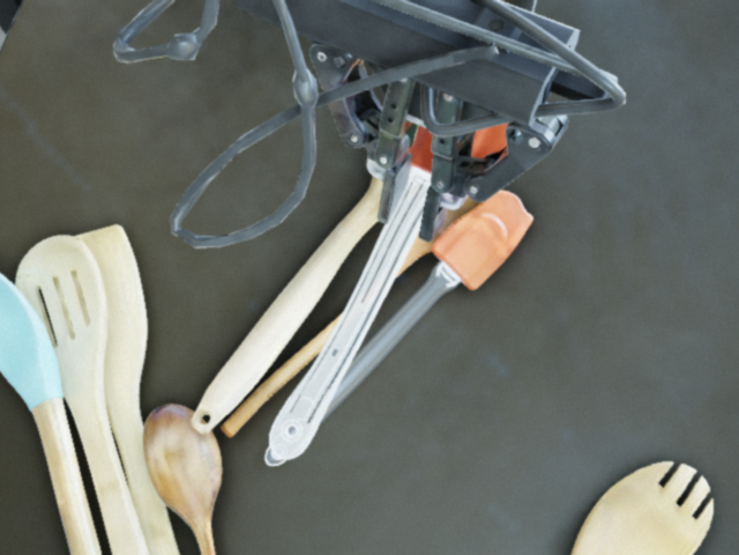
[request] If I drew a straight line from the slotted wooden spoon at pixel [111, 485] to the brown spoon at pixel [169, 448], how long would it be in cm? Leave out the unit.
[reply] 4.0
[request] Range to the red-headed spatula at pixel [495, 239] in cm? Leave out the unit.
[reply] 70.4
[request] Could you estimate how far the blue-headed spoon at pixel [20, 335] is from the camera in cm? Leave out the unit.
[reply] 69.5
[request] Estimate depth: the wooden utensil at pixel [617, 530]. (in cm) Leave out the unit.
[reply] 66.0
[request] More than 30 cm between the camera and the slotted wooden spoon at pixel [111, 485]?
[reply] Yes.
